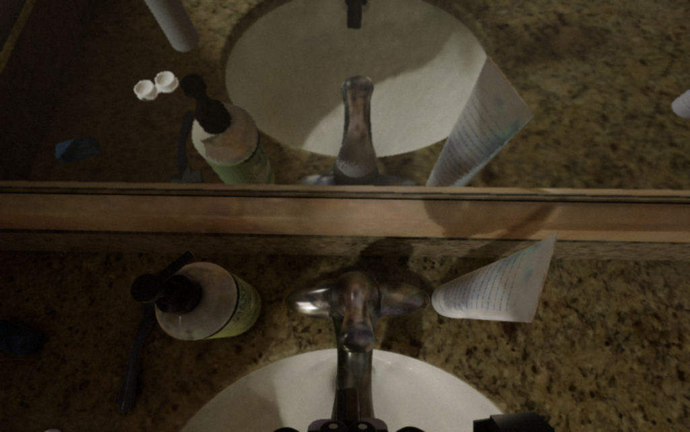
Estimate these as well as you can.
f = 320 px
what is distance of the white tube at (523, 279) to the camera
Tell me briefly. It's about 0.210 metres away.
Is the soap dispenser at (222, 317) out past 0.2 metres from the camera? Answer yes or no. Yes
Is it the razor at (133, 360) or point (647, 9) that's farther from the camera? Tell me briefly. It would be the razor at (133, 360).
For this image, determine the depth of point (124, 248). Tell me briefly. Close to 0.381 metres.
